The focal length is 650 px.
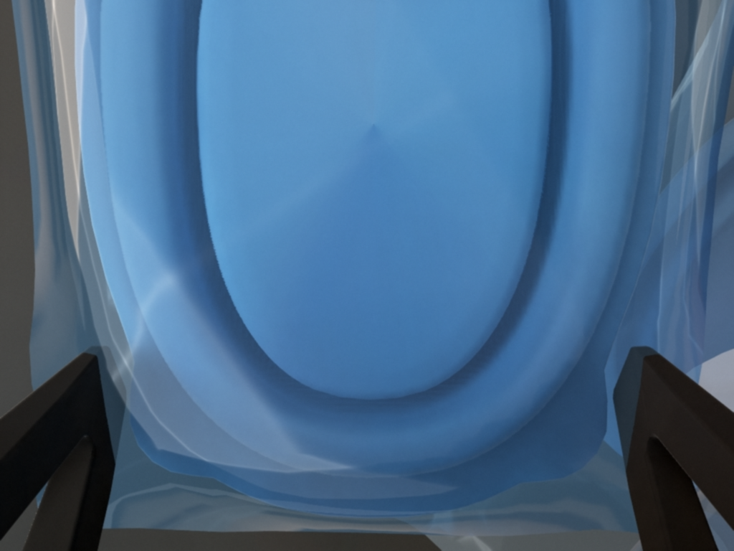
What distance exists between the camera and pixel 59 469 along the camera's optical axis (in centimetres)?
10.4

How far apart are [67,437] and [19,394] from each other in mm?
156

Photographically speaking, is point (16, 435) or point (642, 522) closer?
point (16, 435)

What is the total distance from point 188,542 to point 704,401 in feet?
0.675

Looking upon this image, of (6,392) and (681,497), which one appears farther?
(6,392)

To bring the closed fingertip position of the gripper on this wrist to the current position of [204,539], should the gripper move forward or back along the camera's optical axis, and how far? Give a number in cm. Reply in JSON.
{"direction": "forward", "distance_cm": 12.7}

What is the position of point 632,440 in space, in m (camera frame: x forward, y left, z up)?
(0.110, -0.045, -0.028)

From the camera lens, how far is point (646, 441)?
0.345 ft

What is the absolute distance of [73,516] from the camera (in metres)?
0.101

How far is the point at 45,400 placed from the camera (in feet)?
0.305

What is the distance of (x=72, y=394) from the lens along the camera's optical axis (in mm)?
97

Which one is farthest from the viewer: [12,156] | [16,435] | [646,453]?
[12,156]

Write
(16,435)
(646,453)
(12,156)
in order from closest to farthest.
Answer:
(16,435) → (646,453) → (12,156)

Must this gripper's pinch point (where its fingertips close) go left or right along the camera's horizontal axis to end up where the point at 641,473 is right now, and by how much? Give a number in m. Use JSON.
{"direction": "right", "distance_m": 0.045}

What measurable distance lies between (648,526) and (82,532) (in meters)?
0.091

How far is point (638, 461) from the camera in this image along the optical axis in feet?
0.355

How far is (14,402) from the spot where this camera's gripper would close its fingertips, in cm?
17.3

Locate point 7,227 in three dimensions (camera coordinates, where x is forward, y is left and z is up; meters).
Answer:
(0.214, 0.119, 0.016)

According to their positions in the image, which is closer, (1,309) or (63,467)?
(63,467)

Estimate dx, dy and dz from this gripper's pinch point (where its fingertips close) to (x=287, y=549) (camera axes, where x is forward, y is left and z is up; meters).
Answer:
(0.126, 0.030, -0.086)

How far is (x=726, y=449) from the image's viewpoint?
83 mm

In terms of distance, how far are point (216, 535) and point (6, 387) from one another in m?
0.093

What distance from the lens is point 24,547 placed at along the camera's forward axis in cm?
9.9

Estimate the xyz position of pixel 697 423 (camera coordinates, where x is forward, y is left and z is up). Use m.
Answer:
(0.089, -0.046, -0.020)

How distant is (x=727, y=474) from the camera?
0.083m
